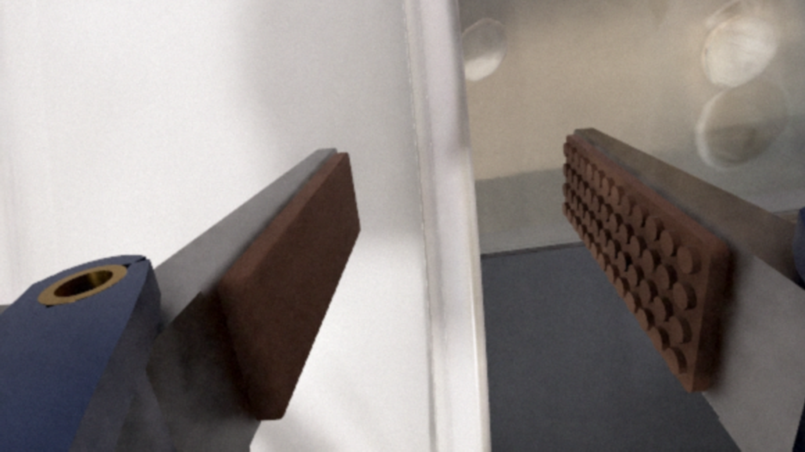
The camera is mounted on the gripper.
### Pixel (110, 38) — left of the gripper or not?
Yes.

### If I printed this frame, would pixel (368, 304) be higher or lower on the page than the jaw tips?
Pixel (368, 304) is lower in the frame.

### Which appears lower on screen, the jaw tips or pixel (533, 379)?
In the image, pixel (533, 379) appears lower than the jaw tips.

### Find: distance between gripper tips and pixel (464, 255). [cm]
roughly 3.6 cm

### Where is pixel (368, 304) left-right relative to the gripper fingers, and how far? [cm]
3.7 cm left, approximately.

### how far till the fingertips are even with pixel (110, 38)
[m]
Close to 0.134 m.

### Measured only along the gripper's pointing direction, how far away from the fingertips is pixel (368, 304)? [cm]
Around 6.6 cm forward.

